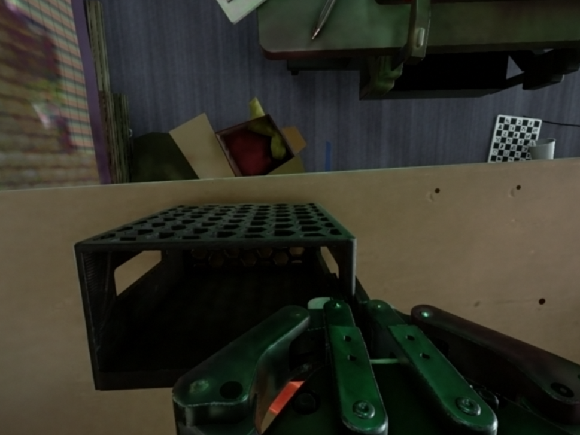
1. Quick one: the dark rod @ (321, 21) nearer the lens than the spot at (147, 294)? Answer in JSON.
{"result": false}
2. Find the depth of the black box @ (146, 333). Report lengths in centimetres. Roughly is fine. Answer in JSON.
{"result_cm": 17}
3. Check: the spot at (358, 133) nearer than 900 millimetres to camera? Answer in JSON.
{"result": false}
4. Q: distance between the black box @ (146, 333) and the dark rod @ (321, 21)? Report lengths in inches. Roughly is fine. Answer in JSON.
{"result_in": 13}
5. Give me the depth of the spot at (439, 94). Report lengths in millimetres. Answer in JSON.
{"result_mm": 480}
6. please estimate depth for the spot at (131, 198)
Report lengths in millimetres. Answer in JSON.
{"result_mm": 264}
